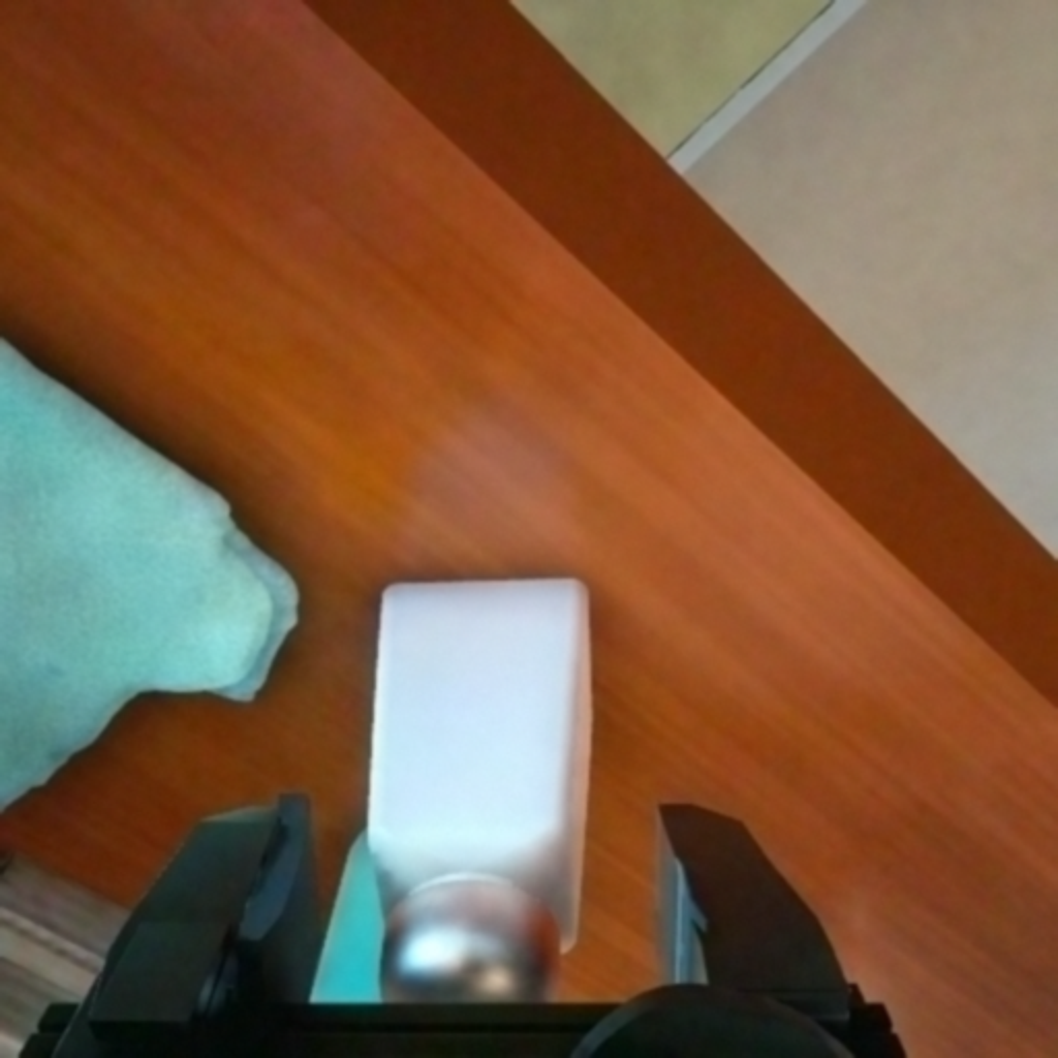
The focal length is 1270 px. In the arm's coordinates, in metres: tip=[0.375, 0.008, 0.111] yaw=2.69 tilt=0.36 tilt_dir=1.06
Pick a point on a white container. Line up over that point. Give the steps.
White container: pixel (470, 649)
Spot straight below the gripper: (502, 647)
Offset right in the picture ≈ -0.005 m
Offset up in the picture ≈ 0.014 m
Picture right, in the arm's axes = (cos(yaw), sin(yaw)) = (cos(2.69), sin(2.69)) = (-0.900, 0.436)
Picture up, in the arm's axes = (-sin(yaw), cos(yaw)) = (-0.436, -0.900)
Move = offset right · picture right + offset up · picture up = -0.005 · (-0.900, 0.436) + 0.014 · (-0.436, -0.900) = (-0.002, -0.015) m
New position = tip + move = (0.375, 0.008) + (-0.002, -0.015) = (0.373, -0.007) m
Length of the move = √((-0.002)² + (-0.015)²) = 0.015 m
Lined up to begin with (within 0.02 m)? 0.015 < 0.02, so yes
